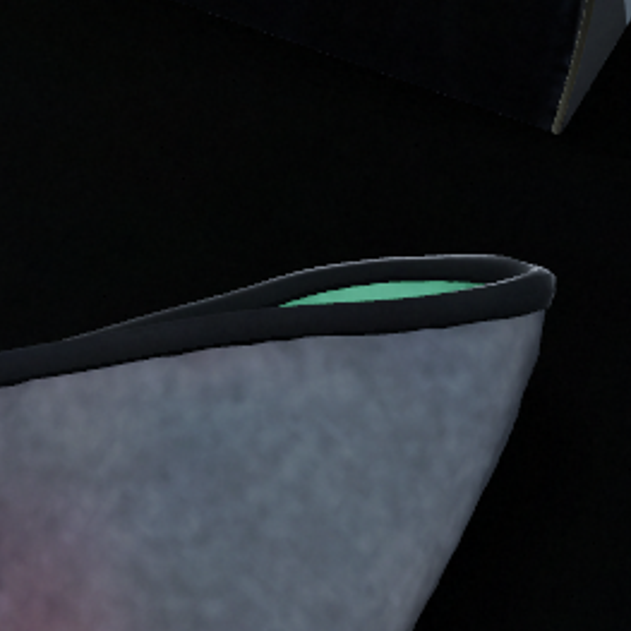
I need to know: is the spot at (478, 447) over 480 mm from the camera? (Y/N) Y
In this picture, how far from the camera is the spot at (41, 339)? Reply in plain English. It's roughly 1090 mm from the lens.
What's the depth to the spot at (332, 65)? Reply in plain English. Roughly 1151 mm.
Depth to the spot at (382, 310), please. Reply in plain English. 1025 mm or so.
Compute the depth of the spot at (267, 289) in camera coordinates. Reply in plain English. Around 1076 mm.
